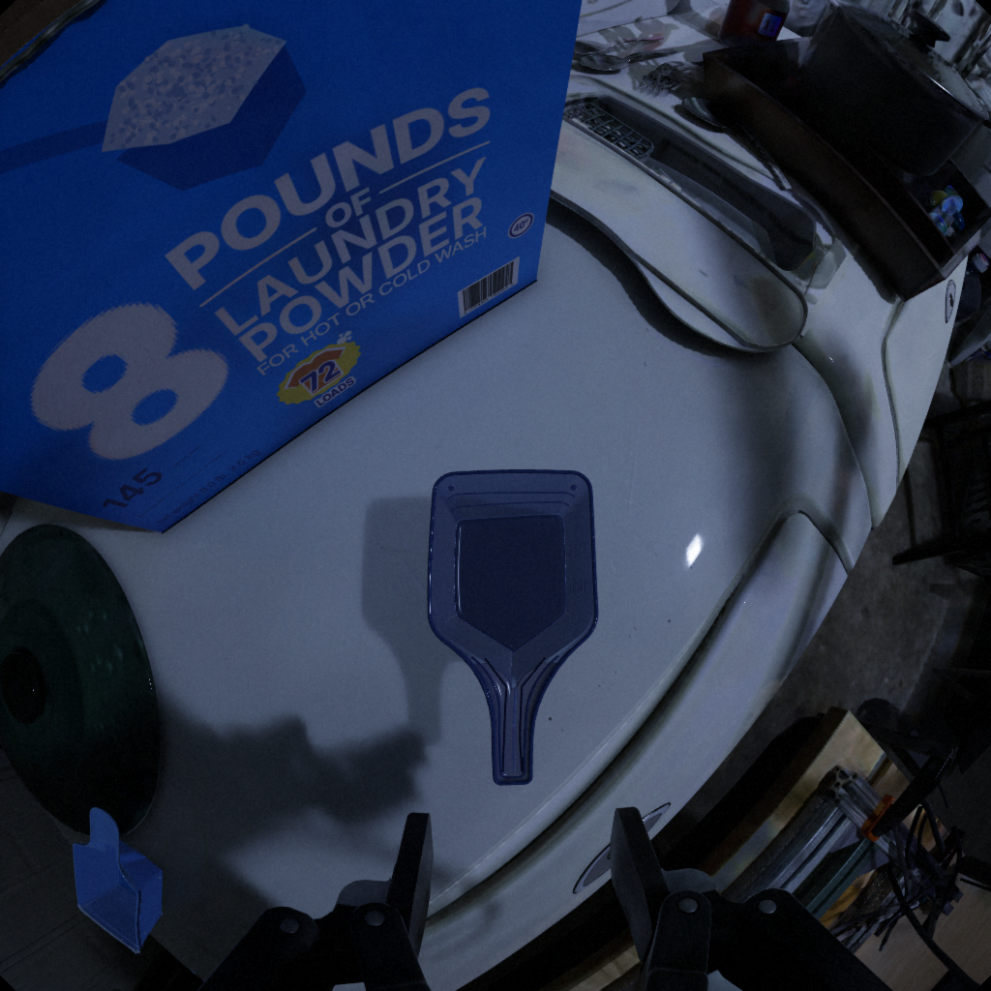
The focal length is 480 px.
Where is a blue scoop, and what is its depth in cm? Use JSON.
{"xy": [519, 569], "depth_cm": 24.5}
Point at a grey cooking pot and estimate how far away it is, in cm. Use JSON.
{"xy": [868, 109], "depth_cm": 23.3}
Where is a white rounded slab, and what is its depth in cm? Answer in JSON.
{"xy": [662, 225], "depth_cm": 27.4}
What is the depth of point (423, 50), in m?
0.10
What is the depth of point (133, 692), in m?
0.22
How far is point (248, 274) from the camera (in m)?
0.14
